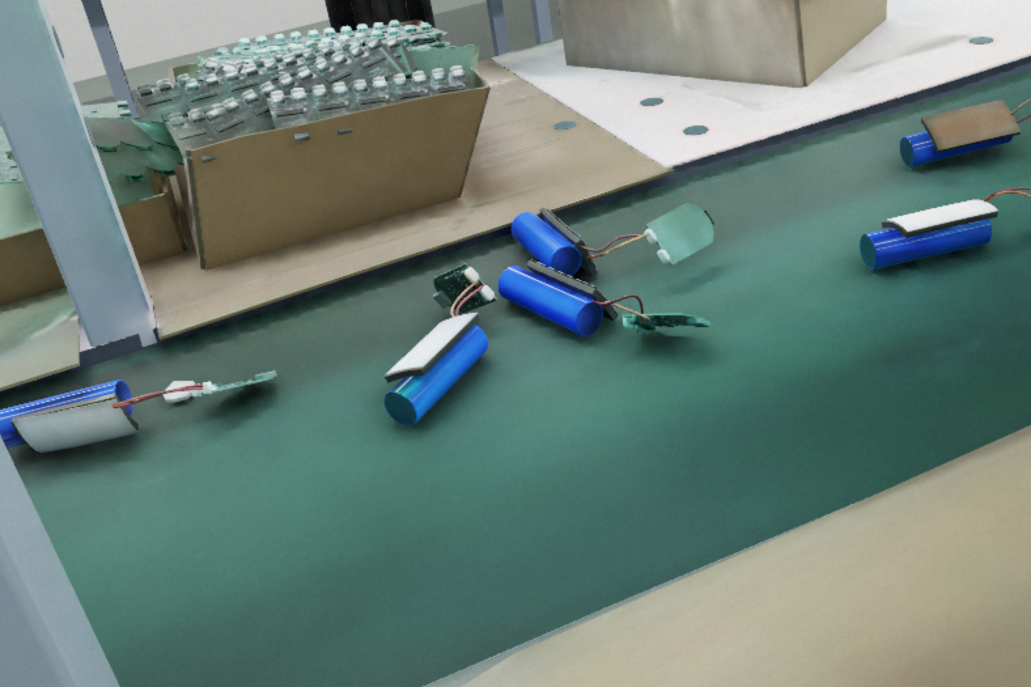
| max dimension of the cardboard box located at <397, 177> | 193 millimeters |
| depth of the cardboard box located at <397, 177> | 693 millimeters |
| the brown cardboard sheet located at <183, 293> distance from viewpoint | 653 millimeters |
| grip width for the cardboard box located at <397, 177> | 75 millimeters |
